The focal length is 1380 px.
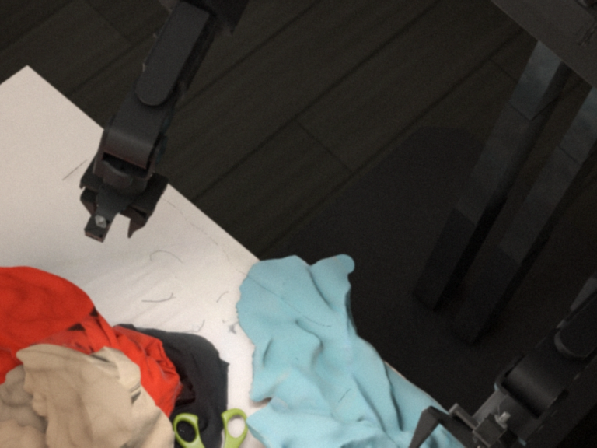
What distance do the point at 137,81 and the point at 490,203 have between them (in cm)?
67.9

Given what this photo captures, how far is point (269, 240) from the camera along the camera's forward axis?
9.284 ft

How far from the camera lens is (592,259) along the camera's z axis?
103.03 inches

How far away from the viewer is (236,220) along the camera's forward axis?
284.2 centimetres

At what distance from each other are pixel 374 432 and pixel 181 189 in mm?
1148

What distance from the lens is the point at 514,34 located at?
3.135 metres

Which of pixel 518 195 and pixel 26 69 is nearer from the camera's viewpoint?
pixel 26 69

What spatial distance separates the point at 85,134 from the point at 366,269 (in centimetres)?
70.5

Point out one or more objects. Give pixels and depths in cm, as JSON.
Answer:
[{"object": "green handled scissors", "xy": [230, 412], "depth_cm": 186.3}]

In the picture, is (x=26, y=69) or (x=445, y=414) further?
(x=26, y=69)

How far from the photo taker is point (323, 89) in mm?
3008

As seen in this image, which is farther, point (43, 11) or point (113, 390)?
point (43, 11)

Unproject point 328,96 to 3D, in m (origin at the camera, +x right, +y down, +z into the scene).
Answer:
(0.065, -0.277, 3.002)

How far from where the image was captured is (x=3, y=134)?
79.92 inches

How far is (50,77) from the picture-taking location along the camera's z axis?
2941mm

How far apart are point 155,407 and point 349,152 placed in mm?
1314

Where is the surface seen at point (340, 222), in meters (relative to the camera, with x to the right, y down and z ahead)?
(0.078, -0.002, 2.587)

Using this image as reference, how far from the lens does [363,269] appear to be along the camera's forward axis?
2.550 meters
